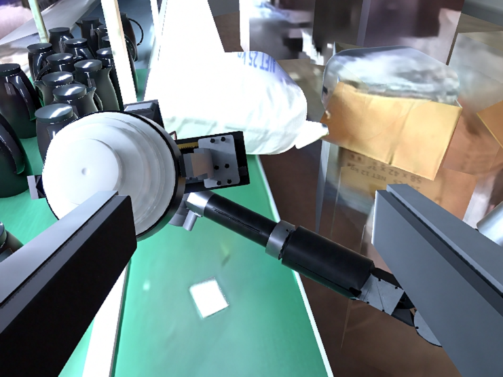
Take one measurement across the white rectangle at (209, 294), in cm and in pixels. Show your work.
Real size: about 5.1 cm
Opposite edges: (195, 302), (220, 289)
Apparent size = sqrt((220 - 195)^2 + (302 - 289)^2) = 28 px
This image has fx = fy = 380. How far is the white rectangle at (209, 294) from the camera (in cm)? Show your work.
Distance from the camera = focal length * real size / apparent size = 380 * 5.1 / 28 = 69.2 cm
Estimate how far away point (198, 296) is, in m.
0.692
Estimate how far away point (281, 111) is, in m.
0.971
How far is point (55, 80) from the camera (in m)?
0.997
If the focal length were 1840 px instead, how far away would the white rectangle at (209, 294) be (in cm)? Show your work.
Distance from the camera = focal length * real size / apparent size = 1840 * 5.1 / 28 = 335.1 cm
